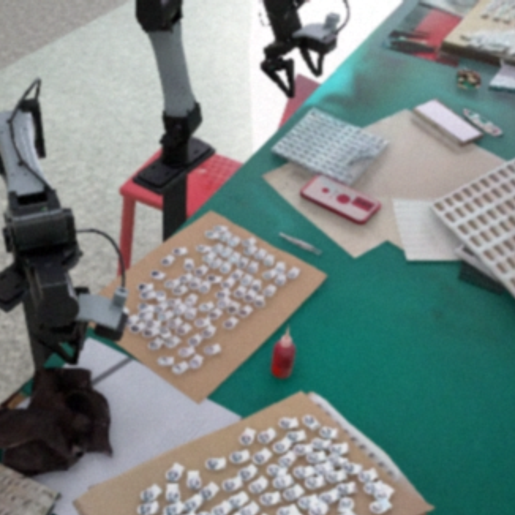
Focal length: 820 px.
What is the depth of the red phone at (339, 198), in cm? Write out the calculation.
Real size ≈ 16.5 cm
Edge pixels: (306, 183), (372, 214)
Size in pixels = sqrt((372 - 306)^2 + (214 - 183)^2) = 73 px
Depth = focal length * real size / size in pixels = 820 * 16.5 / 73 = 185.3 cm
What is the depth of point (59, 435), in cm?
132.0
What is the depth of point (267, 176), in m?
1.854
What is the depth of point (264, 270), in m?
1.651
